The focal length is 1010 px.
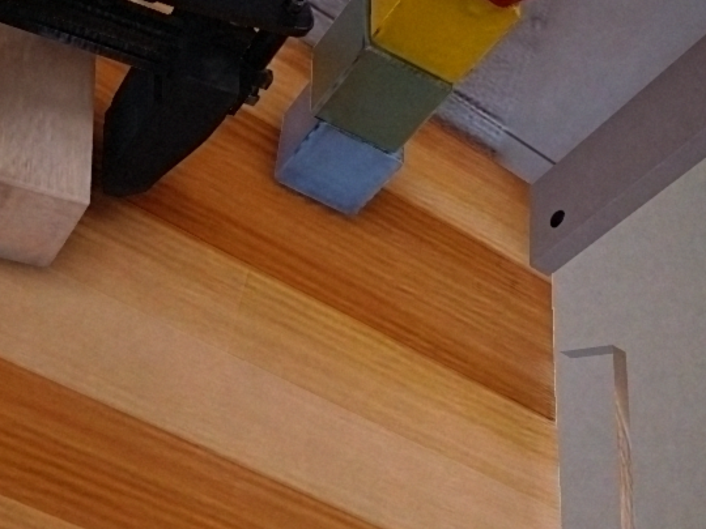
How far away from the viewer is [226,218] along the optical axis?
0.29m

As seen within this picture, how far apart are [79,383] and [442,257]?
5.58 inches

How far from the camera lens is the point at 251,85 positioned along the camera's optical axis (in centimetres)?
24.2

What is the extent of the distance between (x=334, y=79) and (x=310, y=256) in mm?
54

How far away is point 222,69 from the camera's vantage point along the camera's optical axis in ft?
0.75

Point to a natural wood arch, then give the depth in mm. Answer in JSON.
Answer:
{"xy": [3, 208], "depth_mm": 224}

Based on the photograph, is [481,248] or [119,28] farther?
[481,248]

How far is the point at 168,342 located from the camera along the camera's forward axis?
0.26m

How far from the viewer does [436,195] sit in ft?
1.16

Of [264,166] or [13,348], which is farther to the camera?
[264,166]

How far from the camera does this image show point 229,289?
0.28 m

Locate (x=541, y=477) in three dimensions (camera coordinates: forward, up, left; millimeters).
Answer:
(306, -64, -57)

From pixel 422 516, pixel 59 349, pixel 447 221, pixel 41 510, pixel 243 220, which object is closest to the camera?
pixel 41 510

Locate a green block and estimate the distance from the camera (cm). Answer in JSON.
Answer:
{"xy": [379, 109], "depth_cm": 28.5}

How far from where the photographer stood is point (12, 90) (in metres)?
0.23

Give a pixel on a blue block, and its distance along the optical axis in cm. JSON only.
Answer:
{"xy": [349, 167], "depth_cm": 30.4}

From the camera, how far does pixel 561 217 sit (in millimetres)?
356

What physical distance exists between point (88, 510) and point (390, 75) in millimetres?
138

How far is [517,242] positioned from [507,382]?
6.4 cm

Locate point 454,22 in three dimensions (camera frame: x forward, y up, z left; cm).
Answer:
(26.4, 6.3, -2.6)
